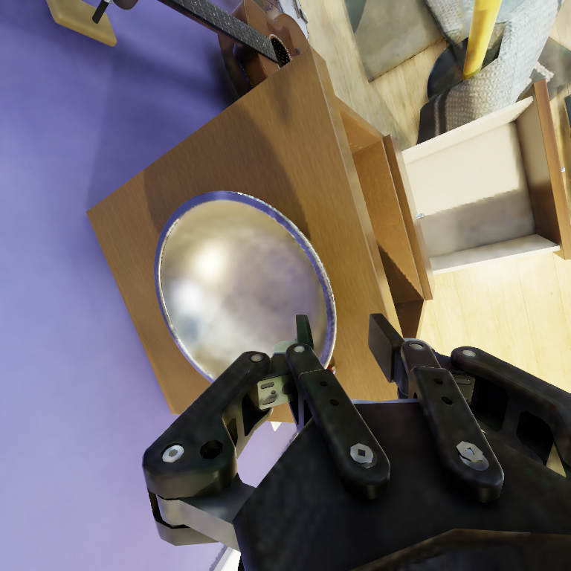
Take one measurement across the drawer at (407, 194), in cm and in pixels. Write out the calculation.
Physical span ≈ 35.2 cm
Opposite edges: (392, 136), (434, 294)
Apparent span = √((434 − 392)² + (294 − 136)²) = 163 px
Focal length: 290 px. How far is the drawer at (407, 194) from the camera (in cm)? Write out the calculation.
Distance = focal length × physical span / apparent span = 290 × 35.2 / 163 = 62.6 cm
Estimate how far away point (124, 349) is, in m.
0.47
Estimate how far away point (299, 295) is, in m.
0.31
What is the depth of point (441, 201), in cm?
83.7
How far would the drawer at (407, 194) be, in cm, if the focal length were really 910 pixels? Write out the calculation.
Distance = focal length × physical span / apparent span = 910 × 35.2 / 163 = 196.5 cm
